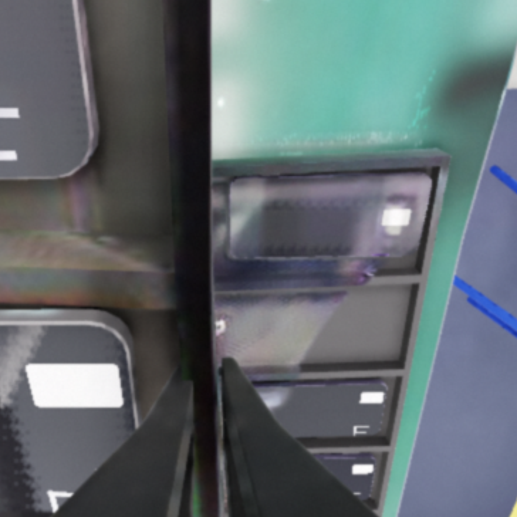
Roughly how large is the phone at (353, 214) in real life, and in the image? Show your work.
Physical size ≈ 16.2 cm
Edges: (230, 217), (425, 213)
Size in the image = sqrt((425 - 230)^2 + (217 - 213)^2) = 195 px
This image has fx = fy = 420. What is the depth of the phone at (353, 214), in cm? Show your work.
Depth = focal length * physical size / size in the image = 420 * 16.2 / 195 = 34.9 cm
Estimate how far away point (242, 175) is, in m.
0.34
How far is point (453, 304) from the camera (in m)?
1.32
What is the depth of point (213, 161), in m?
0.35
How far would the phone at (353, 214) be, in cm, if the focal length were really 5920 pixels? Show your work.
Depth = focal length * physical size / size in the image = 5920 * 16.2 / 195 = 491.8 cm
